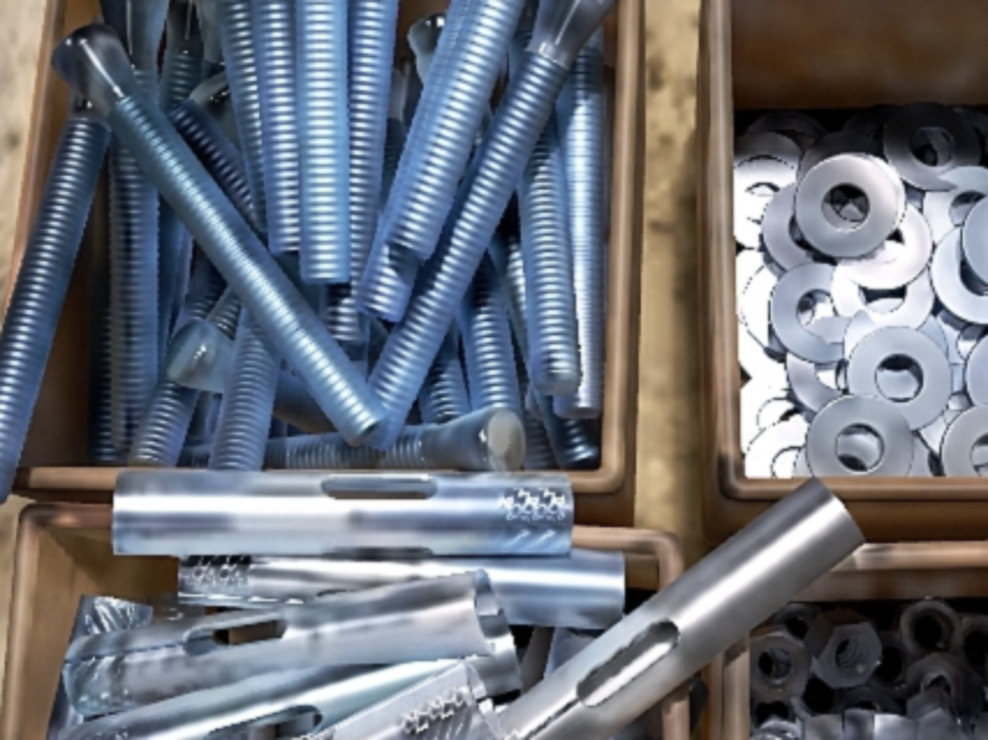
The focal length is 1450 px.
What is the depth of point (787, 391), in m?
0.339
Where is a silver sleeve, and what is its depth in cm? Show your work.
Pixel: (730, 607)
Edge pixels: (629, 614), (680, 681)
Size in the image = sqrt((680 - 629)**2 + (681 - 614)**2) = 84 px
Physical size ~ 1.2 cm
Distance = focal length * physical size / size in the image = 1450 * 1.2 / 84 = 20.7 cm
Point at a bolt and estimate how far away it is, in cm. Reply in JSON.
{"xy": [443, 132], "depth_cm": 23.3}
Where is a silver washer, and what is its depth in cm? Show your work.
Pixel: (813, 188)
Edge pixels: (794, 206), (897, 206)
Size in the image = 897 - 794 = 103 px
Physical size ~ 2.4 cm
Distance = focal length * physical size / size in the image = 1450 * 2.4 / 103 = 33.8 cm
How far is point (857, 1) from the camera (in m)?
0.305
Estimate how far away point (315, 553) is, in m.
0.224
